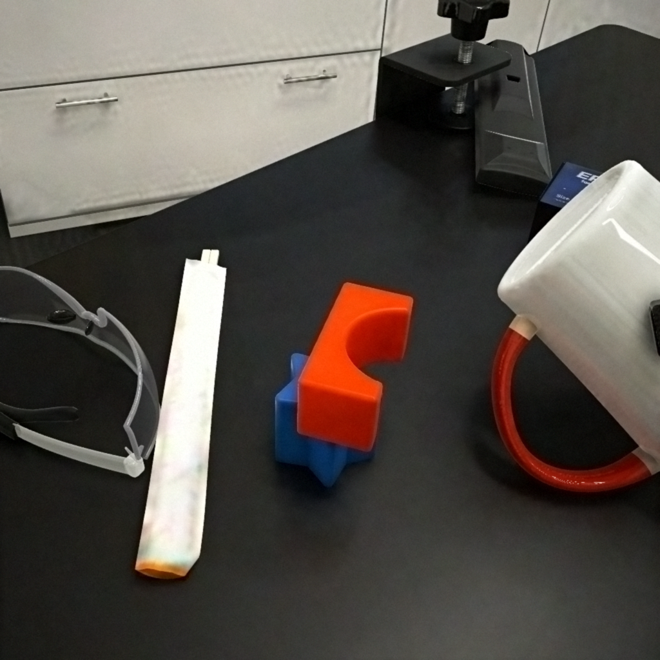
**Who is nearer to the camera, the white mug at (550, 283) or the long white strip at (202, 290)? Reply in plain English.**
It looks like the white mug is nearer.

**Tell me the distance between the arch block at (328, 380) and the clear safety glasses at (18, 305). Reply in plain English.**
About 194 mm.

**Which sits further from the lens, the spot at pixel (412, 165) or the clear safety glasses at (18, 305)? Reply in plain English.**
The spot at pixel (412, 165) is deeper.

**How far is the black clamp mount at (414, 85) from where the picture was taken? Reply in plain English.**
It's roughly 586 mm from the lens.

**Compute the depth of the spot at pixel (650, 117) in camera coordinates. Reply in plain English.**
It's 592 mm away.

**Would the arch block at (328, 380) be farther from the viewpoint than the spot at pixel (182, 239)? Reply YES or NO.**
NO

